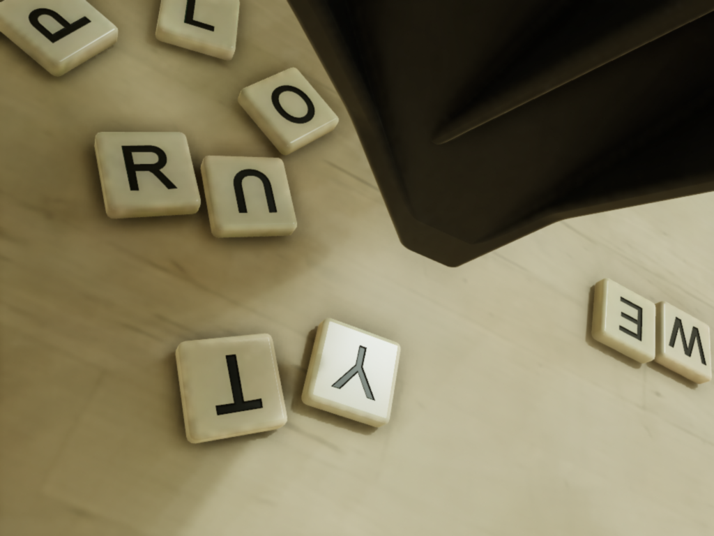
Which is nearer to us in this shot, the surface at (655, 4) or the surface at (259, 118)?
the surface at (655, 4)

What depth would a depth sensor at the camera report for the surface at (431, 103) (inches)?
3.1 inches

Estimate depth: the surface at (106, 458). (in inches)
4.3 inches

So which is further, the surface at (699, 331) or the surface at (93, 481)?
the surface at (699, 331)

At what distance from the camera does the surface at (668, 390) appear (inches)?
6.9 inches

Distance of the surface at (655, 4) relative to the surface at (699, 331) (inches)?
6.3 inches

